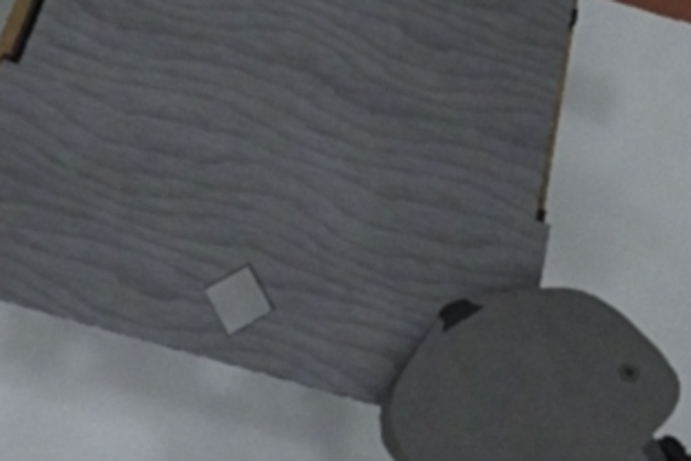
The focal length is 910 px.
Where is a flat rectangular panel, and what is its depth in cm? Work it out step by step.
Location: (96, 180)
Endpoints: (35, 23), (540, 188)
Apparent size = sqrt((540 - 35)**2 + (188 - 23)**2) = 531 px
Real size ~ 12.8 cm
Depth = focal length * real size / apparent size = 910 * 12.8 / 531 = 21.9 cm
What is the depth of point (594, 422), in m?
0.184
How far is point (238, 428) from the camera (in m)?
0.287
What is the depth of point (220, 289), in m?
0.300
